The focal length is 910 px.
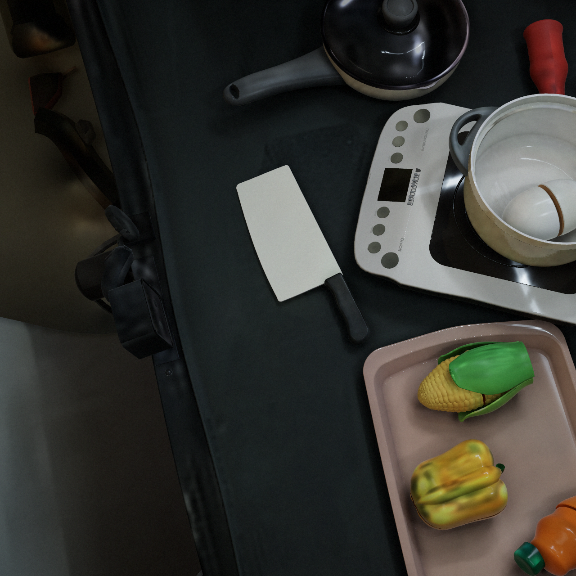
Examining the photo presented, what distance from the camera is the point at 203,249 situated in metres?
0.692

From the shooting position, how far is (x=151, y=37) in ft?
2.499

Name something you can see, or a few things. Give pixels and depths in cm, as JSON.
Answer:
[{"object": "red toy", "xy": [545, 59], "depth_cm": 72.2}, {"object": "cleaver", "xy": [297, 255], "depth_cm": 68.4}, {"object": "frying pan", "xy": [316, 74], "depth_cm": 71.5}, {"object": "yellow pepper", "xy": [468, 496], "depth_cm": 58.0}]

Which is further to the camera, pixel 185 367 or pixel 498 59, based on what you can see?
pixel 498 59

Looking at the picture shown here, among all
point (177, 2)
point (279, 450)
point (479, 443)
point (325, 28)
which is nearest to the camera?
point (479, 443)

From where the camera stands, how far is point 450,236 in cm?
65.9

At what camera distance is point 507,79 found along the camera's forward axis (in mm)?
748

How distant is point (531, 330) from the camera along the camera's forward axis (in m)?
0.655

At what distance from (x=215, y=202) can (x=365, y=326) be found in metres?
0.155

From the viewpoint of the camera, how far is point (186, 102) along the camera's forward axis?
73.9 cm

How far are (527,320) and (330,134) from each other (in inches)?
8.42

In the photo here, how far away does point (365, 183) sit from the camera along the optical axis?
712 mm

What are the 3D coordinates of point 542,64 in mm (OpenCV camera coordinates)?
(202, -178, 722)

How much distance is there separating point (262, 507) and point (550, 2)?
0.487 meters

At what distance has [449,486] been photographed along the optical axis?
58.0 cm

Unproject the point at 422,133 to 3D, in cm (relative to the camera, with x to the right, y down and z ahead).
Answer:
(10.2, -11.7, 69.1)

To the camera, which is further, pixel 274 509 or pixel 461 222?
pixel 461 222

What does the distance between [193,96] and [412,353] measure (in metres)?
0.277
